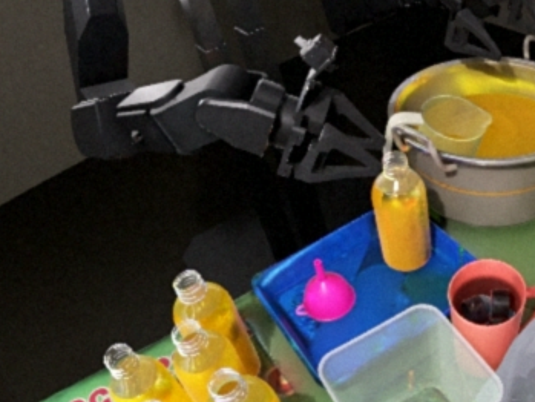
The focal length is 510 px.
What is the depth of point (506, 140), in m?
0.654
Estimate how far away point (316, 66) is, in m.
0.478
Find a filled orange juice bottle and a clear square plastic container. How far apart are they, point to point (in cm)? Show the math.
Filled orange juice bottle: at (400, 184), depth: about 54.2 cm
Clear square plastic container: at (379, 387), depth: about 46.8 cm
Difference across the image: about 20.1 cm
Depth difference = 54.2 - 46.8 = 7.4 cm
Total distance = sqrt(difference across the image^2 + depth difference^2) = sqrt(20.1^2 + 7.4^2) = 21.4 cm
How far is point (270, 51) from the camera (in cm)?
104.6
